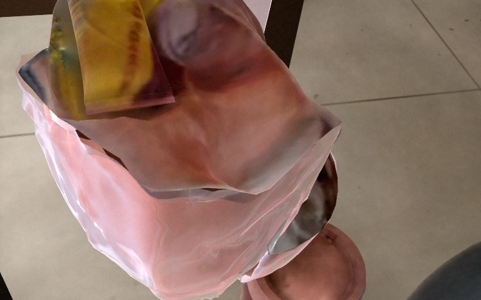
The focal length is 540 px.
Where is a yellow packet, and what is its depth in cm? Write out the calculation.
Location: (113, 31)
Edges: (79, 58), (153, 46)
Size in the image = sqrt((153 - 79)^2 + (58 - 46)^2) = 75 px
Real size ≈ 3.2 cm
Depth = focal length * real size / size in the image = 540 * 3.2 / 75 = 23.0 cm
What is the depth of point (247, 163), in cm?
23.2
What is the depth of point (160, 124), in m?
0.214
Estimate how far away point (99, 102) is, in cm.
22.0
